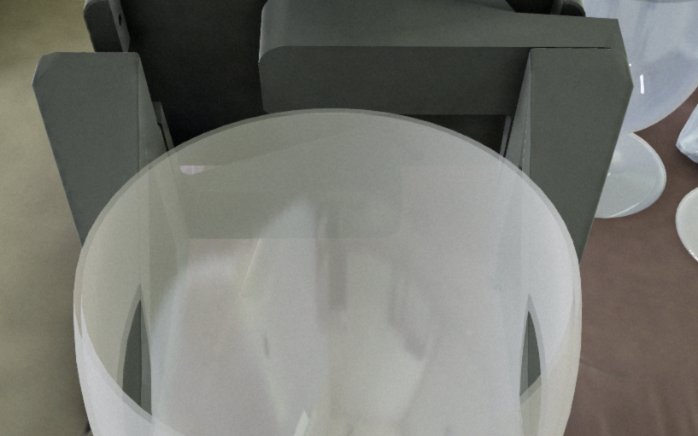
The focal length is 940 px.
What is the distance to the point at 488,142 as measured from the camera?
236 mm

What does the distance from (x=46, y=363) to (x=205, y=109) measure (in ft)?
3.78

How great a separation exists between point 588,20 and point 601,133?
2.7 centimetres

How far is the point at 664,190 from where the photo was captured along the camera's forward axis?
406 millimetres

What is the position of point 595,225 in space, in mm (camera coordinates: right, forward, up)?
(104, 390, -3)

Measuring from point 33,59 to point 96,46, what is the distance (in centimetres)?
171.6

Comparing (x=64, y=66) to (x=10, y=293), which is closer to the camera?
(x=64, y=66)

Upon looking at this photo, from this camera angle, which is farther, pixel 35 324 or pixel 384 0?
pixel 35 324

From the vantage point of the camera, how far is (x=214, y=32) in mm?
204

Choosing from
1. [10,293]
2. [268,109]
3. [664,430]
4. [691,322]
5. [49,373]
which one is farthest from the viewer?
[10,293]

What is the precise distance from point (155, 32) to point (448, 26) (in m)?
0.07

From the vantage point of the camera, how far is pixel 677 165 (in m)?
0.42

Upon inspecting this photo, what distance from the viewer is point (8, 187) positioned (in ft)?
5.07

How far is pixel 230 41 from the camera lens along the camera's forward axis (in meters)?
0.21

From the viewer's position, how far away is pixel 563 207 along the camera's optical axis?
0.17 m

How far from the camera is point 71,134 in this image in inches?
6.74

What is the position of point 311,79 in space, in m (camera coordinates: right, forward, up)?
(-0.007, 0.185, 0.027)
